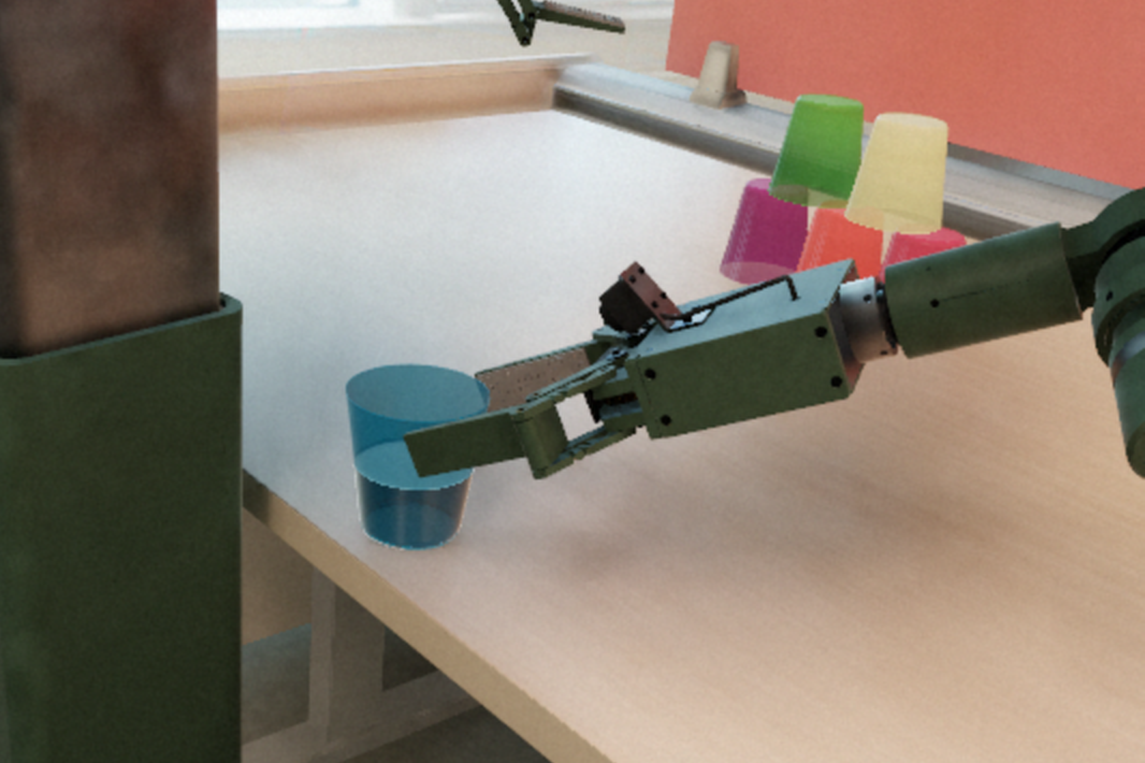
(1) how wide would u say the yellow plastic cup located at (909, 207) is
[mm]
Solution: 66 millimetres
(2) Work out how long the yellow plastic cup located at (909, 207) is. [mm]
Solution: 96 millimetres
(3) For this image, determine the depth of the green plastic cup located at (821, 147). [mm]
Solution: 1118 millimetres
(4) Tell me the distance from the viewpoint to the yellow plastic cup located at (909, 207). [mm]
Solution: 1069 millimetres
